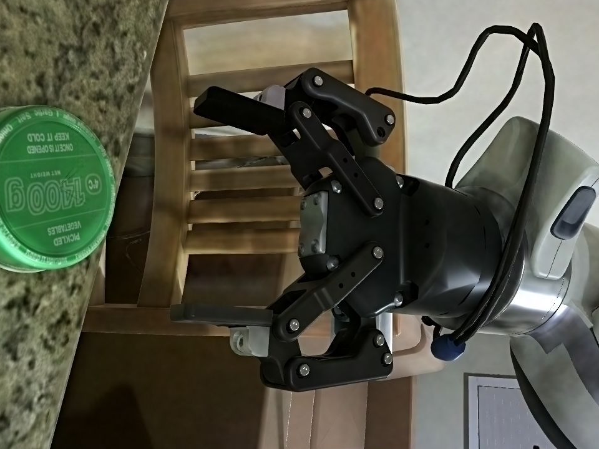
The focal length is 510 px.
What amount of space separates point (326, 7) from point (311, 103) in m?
0.491

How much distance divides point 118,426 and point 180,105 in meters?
0.773

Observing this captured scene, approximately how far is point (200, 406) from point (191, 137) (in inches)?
24.24

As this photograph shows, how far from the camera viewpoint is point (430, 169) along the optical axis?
52.30 inches

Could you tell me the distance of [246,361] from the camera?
1.097 m

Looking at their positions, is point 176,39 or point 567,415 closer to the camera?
point 567,415

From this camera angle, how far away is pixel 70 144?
23.4 cm

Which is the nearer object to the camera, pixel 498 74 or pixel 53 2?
pixel 53 2

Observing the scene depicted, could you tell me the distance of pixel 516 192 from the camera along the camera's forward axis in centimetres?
27.9

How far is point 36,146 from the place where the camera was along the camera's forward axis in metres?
0.218

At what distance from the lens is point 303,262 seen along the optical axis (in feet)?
0.810

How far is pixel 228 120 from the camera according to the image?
0.239 meters

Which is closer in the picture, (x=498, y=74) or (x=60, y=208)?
(x=60, y=208)

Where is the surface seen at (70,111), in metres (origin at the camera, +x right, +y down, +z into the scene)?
(-0.112, -0.056, 0.255)

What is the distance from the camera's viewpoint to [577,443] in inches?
11.03

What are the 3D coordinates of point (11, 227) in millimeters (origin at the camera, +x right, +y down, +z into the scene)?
(-113, 1, 206)

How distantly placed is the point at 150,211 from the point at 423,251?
3.863 ft

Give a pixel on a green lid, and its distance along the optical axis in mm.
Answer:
(20, 217), 210 mm
